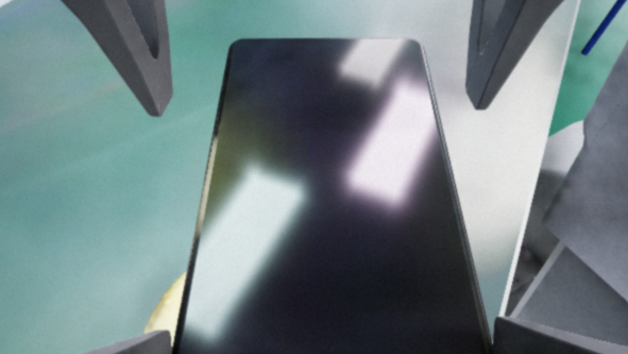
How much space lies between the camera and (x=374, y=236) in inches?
4.90

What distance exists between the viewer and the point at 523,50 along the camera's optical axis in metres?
0.118

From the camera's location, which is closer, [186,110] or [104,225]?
[104,225]

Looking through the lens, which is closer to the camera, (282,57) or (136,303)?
(282,57)

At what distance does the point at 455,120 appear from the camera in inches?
11.19

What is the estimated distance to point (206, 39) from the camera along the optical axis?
33.8cm

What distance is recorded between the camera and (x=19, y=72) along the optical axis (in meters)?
0.318

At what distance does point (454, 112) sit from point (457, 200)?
16.9cm

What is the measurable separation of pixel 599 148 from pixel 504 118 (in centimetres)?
15.7

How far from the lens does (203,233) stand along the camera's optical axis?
126 millimetres

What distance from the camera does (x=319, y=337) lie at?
109mm

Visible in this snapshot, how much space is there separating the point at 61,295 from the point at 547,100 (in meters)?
0.280

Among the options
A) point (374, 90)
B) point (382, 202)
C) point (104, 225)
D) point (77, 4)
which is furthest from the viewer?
point (104, 225)

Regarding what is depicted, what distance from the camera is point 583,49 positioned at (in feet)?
4.856

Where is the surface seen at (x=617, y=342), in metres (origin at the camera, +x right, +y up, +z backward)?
(0.304, -0.166, -0.484)

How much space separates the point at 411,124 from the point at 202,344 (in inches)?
3.37

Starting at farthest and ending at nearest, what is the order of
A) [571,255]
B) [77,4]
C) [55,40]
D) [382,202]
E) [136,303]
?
[571,255], [55,40], [136,303], [382,202], [77,4]

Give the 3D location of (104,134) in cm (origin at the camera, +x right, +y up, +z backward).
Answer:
(-11.7, 2.4, -28.1)

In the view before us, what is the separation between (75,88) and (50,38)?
62 mm

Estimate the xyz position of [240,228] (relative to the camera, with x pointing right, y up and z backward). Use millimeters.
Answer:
(-19, -13, -127)

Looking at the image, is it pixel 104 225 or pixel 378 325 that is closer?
pixel 378 325

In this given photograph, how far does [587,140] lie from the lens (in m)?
0.395

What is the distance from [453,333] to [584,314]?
48.7cm
